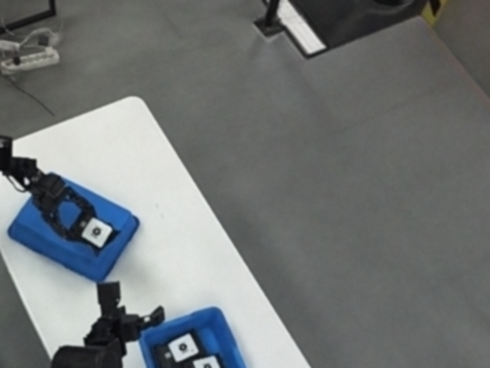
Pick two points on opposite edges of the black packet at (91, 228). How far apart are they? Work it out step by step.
True size ≈ 11.3 cm
Opposite edges: (77, 216), (109, 243)
Apparent size = √((109 - 77)² + (243 - 216)²) = 42 px
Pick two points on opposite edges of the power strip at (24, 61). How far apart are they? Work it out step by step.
True size ≈ 26.0 cm
Opposite edges: (0, 68), (57, 54)
Apparent size = √((57 - 0)² + (68 - 54)²) = 59 px
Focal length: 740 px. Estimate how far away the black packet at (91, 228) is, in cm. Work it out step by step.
Distance from the camera = focal length × true size / apparent size = 740 × 11.3 / 42 = 199.1 cm
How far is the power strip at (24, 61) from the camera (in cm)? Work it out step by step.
Distance from the camera = focal length × true size / apparent size = 740 × 26.0 / 59 = 326.1 cm
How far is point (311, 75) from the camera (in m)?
3.450
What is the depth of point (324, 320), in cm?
290.2
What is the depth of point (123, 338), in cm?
165.0
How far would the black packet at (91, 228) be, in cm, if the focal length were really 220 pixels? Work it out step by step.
Distance from the camera = focal length × true size / apparent size = 220 × 11.3 / 42 = 59.2 cm
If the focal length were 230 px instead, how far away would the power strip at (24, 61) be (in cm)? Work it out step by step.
Distance from the camera = focal length × true size / apparent size = 230 × 26.0 / 59 = 101.4 cm
